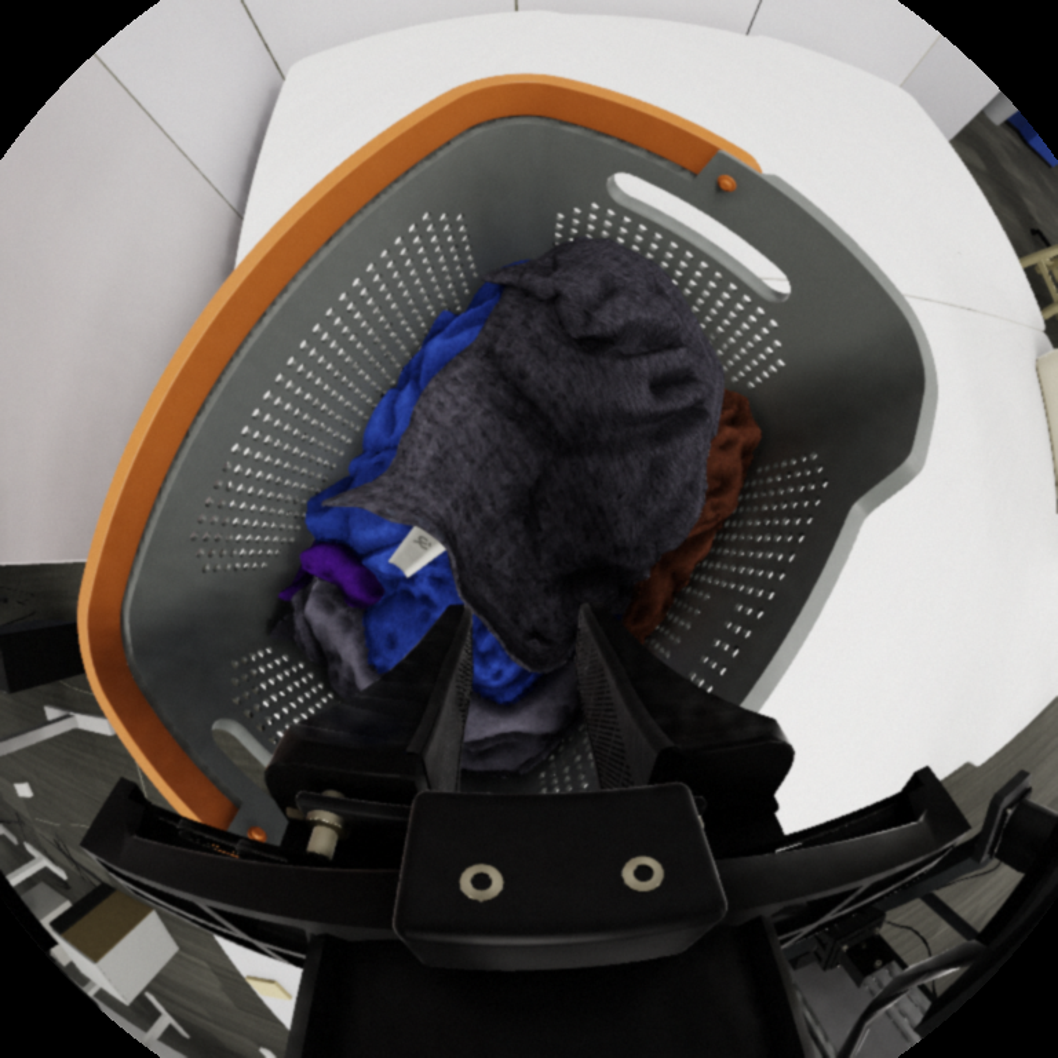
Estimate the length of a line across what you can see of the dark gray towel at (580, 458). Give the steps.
True span ≈ 17.7 cm
Edge pixels: (453, 357), (683, 541)
Span in the image = sqrt((683 - 453)^2 + (541 - 357)^2) = 295 px
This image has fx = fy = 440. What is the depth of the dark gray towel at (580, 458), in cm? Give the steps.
Distance from the camera = focal length * true span / span in the image = 440 * 17.7 / 295 = 26.4 cm
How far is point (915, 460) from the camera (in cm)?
12.5
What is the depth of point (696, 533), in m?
0.263
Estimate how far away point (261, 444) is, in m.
0.200
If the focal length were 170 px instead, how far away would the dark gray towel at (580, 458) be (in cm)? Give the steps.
Distance from the camera = focal length * true span / span in the image = 170 * 17.7 / 295 = 10.2 cm
